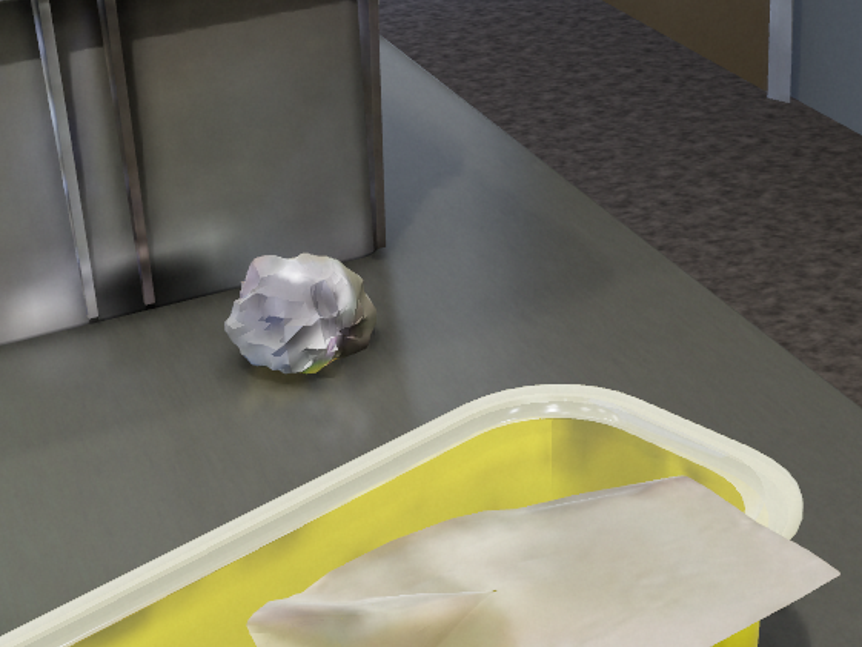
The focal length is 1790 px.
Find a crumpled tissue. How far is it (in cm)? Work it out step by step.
Pixel: (323, 309)
Opposite edges: (230, 313), (376, 313)
Size in the image = 376 - 230 = 146 px
True size ≈ 5.7 cm
Distance from the camera = focal length × true size / size in the image = 1790 × 5.7 / 146 = 69.9 cm
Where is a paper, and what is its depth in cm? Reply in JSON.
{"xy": [663, 600], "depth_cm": 40.3}
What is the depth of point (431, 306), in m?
0.724
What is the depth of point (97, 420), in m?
0.658
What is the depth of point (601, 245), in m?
0.766
